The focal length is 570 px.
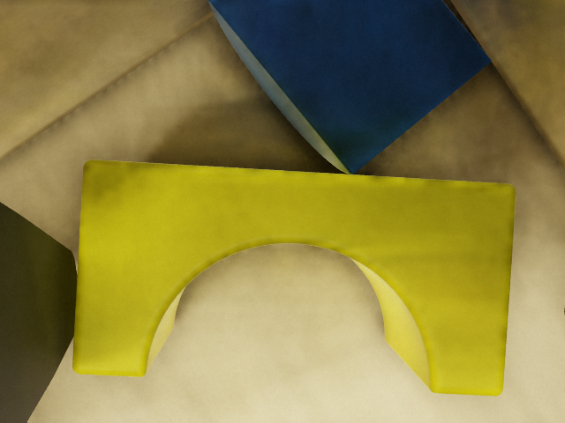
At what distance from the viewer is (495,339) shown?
7.9 centimetres

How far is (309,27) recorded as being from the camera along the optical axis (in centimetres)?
9.2

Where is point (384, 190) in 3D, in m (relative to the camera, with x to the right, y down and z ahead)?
(0.014, -0.003, 0.078)

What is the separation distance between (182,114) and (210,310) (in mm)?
38

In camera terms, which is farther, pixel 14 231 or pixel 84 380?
pixel 84 380

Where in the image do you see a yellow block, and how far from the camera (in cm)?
(132, 210), 7.7 cm

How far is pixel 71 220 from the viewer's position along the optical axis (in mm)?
107

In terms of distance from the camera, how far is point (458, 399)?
0.364ft

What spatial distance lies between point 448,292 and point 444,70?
37 millimetres

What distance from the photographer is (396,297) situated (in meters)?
0.083

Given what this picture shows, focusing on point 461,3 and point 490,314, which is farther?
point 461,3

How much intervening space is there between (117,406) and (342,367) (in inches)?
1.72

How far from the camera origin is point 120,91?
0.353 feet

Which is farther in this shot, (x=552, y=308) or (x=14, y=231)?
(x=552, y=308)

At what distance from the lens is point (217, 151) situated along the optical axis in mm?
109

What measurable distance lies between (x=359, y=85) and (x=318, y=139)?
0.036ft

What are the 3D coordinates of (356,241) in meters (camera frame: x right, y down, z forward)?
(0.010, 0.004, 0.078)

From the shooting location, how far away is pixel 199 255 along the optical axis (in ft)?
0.254
